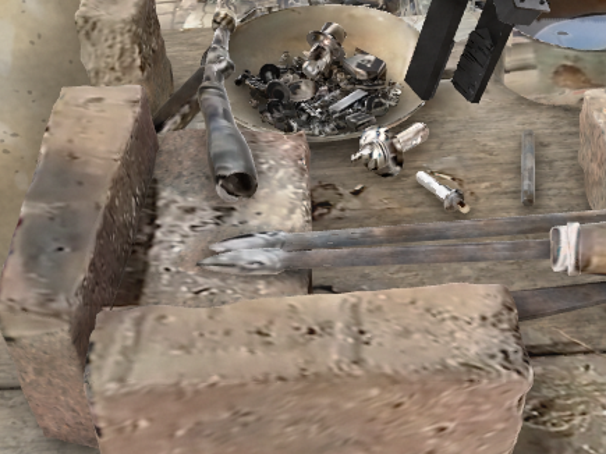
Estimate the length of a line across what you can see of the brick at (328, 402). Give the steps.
Physical size ~ 21.0 cm
Opposite edges: (92, 422), (532, 385)
Apparent size = sqrt((532 - 92)**2 + (422 - 385)**2) = 442 px
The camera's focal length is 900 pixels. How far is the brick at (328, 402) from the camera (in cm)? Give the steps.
Distance = focal length * physical size / apparent size = 900 * 21.0 / 442 = 42.8 cm
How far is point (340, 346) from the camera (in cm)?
43.1
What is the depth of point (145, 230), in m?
0.576
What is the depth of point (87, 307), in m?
0.486
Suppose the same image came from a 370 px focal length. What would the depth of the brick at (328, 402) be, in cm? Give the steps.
Distance = focal length * physical size / apparent size = 370 * 21.0 / 442 = 17.6 cm
